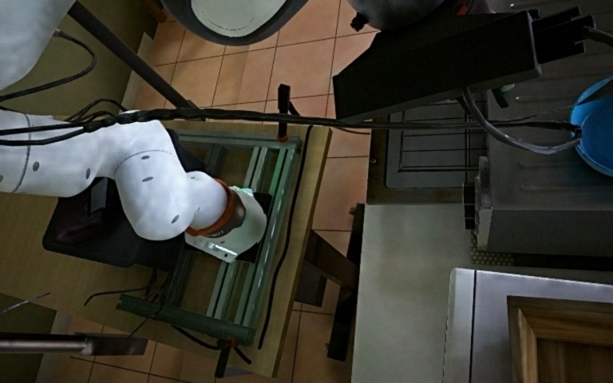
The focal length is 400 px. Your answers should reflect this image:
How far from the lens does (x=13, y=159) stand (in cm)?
50.7

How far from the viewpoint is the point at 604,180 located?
426 mm

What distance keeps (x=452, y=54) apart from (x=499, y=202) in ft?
0.859

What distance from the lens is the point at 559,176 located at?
17.45 inches

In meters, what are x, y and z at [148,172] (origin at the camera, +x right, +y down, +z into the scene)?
(-0.248, -0.030, 0.636)

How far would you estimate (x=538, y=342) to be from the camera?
0.350 m

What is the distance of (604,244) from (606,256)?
0.248ft

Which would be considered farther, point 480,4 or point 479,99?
point 479,99

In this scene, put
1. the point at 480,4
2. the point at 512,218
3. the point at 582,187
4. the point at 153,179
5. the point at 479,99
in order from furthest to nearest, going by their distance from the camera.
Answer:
the point at 479,99 > the point at 153,179 > the point at 512,218 > the point at 582,187 > the point at 480,4

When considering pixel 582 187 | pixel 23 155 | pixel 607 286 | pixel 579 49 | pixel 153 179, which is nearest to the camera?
pixel 579 49

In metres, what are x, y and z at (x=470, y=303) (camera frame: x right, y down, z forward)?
(0.157, 0.108, 0.387)

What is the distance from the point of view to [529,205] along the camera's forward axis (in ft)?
1.458

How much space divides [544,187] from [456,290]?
162 millimetres

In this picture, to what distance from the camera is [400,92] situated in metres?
0.272

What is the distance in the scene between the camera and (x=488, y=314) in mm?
378

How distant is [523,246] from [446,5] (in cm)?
44.5

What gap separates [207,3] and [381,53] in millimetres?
122

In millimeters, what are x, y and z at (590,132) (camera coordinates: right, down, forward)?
(311, -64, 442)

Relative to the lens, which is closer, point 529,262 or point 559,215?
point 559,215

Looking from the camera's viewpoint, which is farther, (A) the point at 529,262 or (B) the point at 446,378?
(A) the point at 529,262

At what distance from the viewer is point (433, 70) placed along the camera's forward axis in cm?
25.7

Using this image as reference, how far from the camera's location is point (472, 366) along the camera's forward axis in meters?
0.368

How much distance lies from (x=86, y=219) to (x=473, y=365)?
2.778 ft
